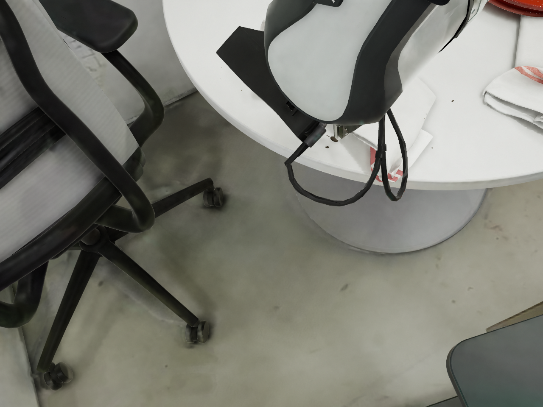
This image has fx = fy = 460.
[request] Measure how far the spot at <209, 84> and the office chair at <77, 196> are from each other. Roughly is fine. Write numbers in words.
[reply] Thirty-five centimetres.
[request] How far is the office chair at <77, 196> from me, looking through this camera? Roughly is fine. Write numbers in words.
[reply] Eighty-seven centimetres.
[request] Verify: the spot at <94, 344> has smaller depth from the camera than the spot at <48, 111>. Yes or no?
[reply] No.
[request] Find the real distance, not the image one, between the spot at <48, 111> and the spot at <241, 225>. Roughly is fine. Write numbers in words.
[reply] Eighty centimetres.
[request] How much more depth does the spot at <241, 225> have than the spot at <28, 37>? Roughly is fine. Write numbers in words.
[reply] Seventy-eight centimetres.
